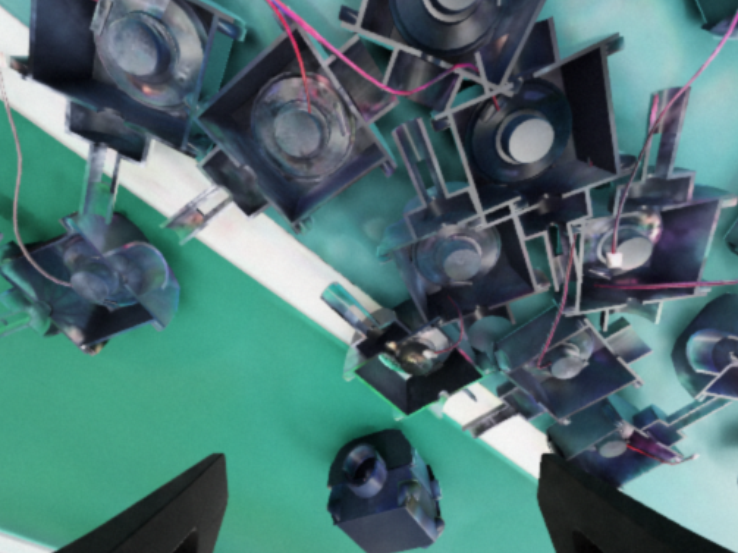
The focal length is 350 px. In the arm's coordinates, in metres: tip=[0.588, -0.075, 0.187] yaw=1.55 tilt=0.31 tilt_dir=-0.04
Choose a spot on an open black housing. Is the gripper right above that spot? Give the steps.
Open black housing: at (266, 137)
Where the gripper would land: (376, 243)
Offset right in the picture ≈ -0.050 m
Offset up in the picture ≈ 0.060 m
Picture right, in the arm's axes = (cos(yaw), sin(yaw)) = (cos(1.55), sin(1.55)) = (0.021, 1.000)
Picture up, in the arm's axes = (-sin(yaw), cos(yaw)) = (-1.000, 0.021)
Move = offset right × picture right + offset up × picture up = -0.050 × (0.021, 1.000) + 0.060 × (-1.000, 0.021) = (-0.061, -0.049) m
Goal = tip + move = (0.588, -0.075) + (-0.061, -0.049) = (0.527, -0.124) m
Distance to move = √((-0.061)² + (-0.049)²) = 0.078 m
Lined up (within 0.02 m)? 0.078 ≥ 0.02, so no
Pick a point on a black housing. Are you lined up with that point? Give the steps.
Black housing: at (71, 270)
Where the gripper would land: (376, 243)
Offset right in the picture ≈ -0.169 m
Offset up in the picture ≈ -0.013 m
Picture right, in the arm's axes = (cos(yaw), sin(yaw)) = (cos(1.55), sin(1.55)) = (0.021, 1.000)
Picture up, in the arm's axes = (-sin(yaw), cos(yaw)) = (-1.000, 0.021)
Move = offset right × picture right + offset up × picture up = -0.169 × (0.021, 1.000) + (-0.013) × (-1.000, 0.021) = (0.009, -0.169) m
Goal = tip + move = (0.588, -0.075) + (0.009, -0.169) = (0.597, -0.244) m
Distance to move = √(0.009² + (-0.169)²) = 0.169 m
Lined up (within 0.02 m)? 0.169 ≥ 0.02, so no
